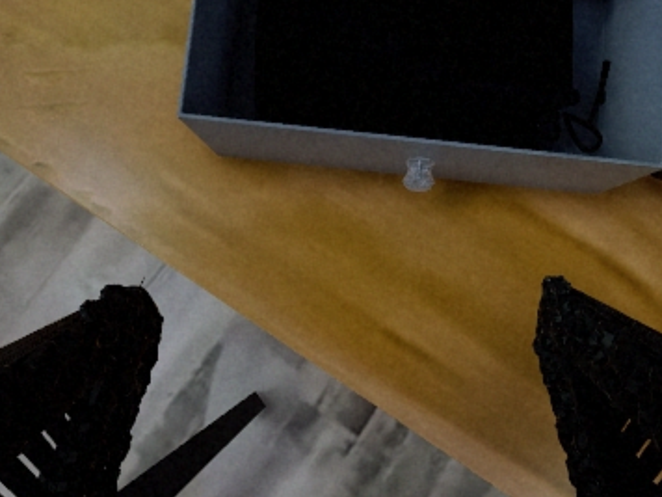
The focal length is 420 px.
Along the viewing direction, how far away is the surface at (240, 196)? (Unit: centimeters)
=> approx. 25.9 cm
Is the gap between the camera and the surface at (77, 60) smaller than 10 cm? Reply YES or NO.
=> NO
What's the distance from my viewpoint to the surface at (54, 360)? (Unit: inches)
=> approx. 2.9 in
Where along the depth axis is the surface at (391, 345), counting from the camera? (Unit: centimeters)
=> approx. 23.8 cm
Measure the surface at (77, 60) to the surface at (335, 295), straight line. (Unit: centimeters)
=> approx. 21.7 cm
